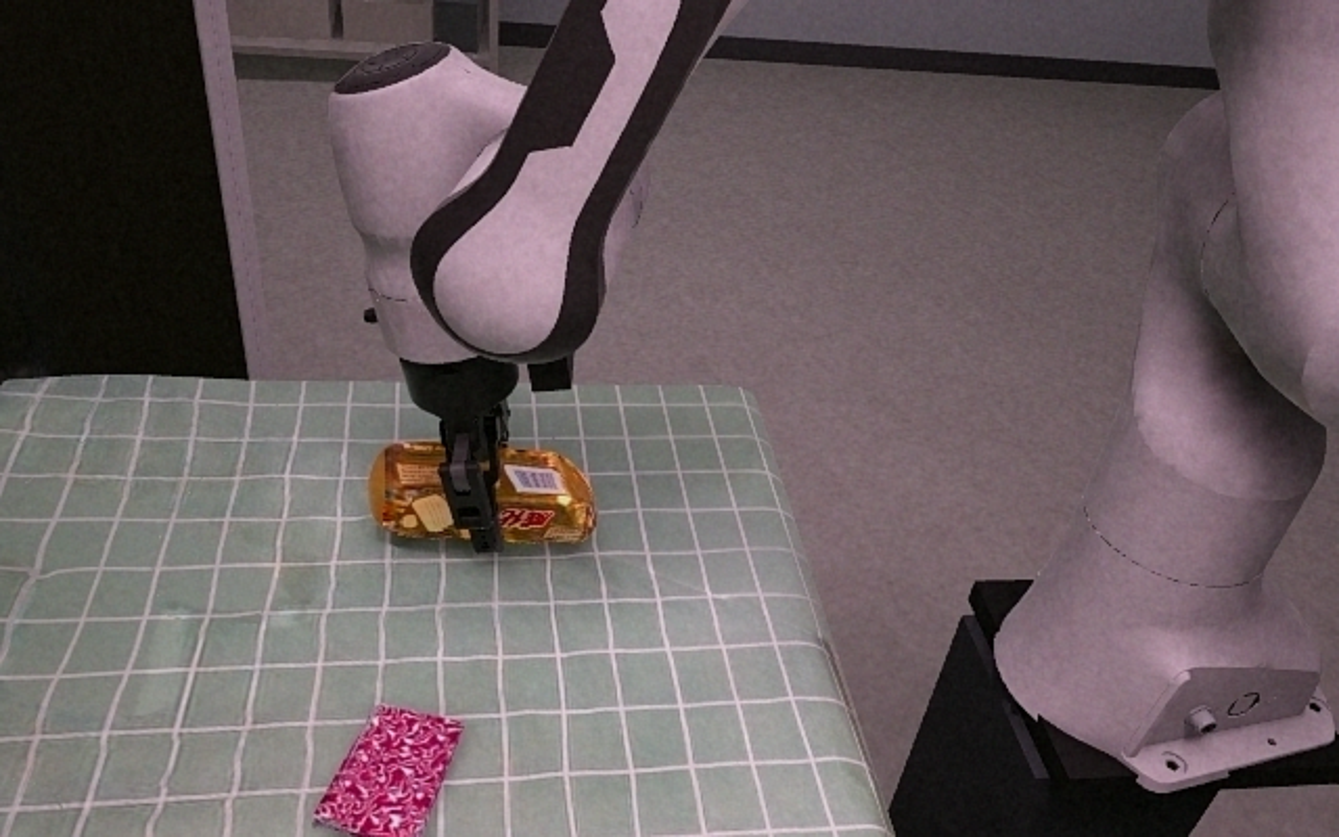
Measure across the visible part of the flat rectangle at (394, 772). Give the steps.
Physical span ≈ 5.6 cm
Endpoints: (351, 754), (436, 790)
Span in the image = √((436 - 351)² + (790 - 754)²) = 92 px
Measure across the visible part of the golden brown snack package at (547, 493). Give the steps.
Physical span ≈ 6.8 cm
Endpoints: (547, 451), (547, 541)
Span in the image = 541 - 451 = 90 px
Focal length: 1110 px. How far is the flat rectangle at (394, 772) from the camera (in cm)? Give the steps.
Depth = focal length · physical span / span in the image = 1110 · 5.6 / 92 = 67.6 cm
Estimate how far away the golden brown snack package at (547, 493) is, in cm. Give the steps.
Depth = focal length · physical span / span in the image = 1110 · 6.8 / 90 = 83.9 cm
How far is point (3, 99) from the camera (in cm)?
88.6
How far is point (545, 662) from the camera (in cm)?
73.5
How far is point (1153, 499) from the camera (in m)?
0.622
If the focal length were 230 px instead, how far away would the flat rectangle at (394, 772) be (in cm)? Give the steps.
Depth = focal length · physical span / span in the image = 230 · 5.6 / 92 = 14.0 cm
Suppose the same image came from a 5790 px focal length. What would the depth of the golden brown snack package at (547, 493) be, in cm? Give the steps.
Depth = focal length · physical span / span in the image = 5790 · 6.8 / 90 = 437.5 cm
